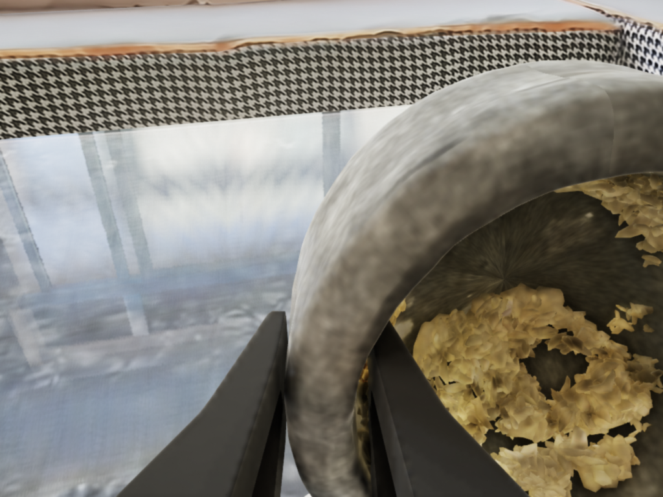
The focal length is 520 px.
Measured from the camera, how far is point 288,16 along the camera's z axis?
49.83 inches

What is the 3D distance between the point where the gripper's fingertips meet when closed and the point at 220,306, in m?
0.20

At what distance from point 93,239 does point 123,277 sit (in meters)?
0.06

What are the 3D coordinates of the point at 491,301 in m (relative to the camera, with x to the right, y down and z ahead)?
(0.040, 0.013, 0.129)

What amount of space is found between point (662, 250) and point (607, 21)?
54.50 inches

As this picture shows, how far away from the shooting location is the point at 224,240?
1.175 feet

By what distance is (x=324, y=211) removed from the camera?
0.329 ft

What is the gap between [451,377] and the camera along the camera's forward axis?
13.0cm

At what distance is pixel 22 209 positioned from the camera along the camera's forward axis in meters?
0.40

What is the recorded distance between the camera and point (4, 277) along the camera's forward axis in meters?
0.33

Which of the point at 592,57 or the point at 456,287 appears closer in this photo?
the point at 456,287

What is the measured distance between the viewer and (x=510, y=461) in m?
0.12

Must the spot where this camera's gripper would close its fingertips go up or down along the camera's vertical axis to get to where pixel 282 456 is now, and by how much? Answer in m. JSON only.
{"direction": "down", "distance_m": 0.022}

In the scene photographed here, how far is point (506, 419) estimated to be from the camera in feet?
0.43

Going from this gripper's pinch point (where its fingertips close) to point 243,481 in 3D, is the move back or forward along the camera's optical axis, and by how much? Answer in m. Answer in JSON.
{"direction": "back", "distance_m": 0.045}

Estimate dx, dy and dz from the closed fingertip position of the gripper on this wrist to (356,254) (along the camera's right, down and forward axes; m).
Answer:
(0.005, -0.016, -0.030)

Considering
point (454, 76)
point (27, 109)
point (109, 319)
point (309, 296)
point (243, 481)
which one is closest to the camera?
point (243, 481)

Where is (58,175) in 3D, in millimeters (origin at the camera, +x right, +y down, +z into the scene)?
(-231, -62, 443)

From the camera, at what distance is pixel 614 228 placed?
121mm

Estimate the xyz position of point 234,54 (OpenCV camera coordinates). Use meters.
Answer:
(-0.201, -0.403, 1.091)

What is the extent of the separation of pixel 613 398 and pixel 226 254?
0.26 metres

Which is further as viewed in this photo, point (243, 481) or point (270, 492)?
point (270, 492)

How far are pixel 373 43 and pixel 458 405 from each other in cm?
113.3

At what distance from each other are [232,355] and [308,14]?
1196 millimetres

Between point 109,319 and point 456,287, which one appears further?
point 109,319

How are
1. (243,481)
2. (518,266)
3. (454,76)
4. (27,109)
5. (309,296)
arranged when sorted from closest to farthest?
(243,481) < (309,296) < (518,266) < (27,109) < (454,76)

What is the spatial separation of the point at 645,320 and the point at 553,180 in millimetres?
77
